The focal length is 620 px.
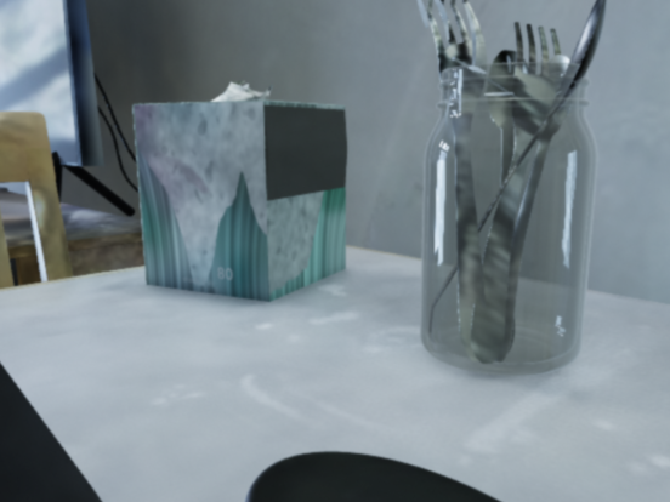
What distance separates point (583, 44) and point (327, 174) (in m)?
0.220

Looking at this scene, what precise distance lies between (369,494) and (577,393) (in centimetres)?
20.6

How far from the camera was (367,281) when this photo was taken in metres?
0.465

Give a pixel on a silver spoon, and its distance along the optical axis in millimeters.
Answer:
[584,47], 279 millimeters

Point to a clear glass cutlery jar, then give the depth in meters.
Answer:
[497,320], 0.273 meters

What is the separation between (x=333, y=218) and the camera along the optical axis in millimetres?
480

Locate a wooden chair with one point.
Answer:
(1,154)

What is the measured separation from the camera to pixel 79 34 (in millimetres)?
927

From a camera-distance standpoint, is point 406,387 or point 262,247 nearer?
point 406,387

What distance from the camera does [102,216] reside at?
48.40 inches

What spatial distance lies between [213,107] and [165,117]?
4.1 centimetres

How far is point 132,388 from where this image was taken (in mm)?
274

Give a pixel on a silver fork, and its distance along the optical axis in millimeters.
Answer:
(467, 50), 310 millimeters

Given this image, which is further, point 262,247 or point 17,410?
point 262,247

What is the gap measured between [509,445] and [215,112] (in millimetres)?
279

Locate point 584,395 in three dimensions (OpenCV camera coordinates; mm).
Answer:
(106, 62, 262)

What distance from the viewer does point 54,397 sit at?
0.266 m

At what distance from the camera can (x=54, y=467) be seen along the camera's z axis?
0.066 metres

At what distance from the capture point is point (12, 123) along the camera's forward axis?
0.834 m

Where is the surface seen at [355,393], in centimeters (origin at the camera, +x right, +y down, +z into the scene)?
(0.9, 6.2, 26.7)

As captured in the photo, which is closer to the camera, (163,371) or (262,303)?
(163,371)
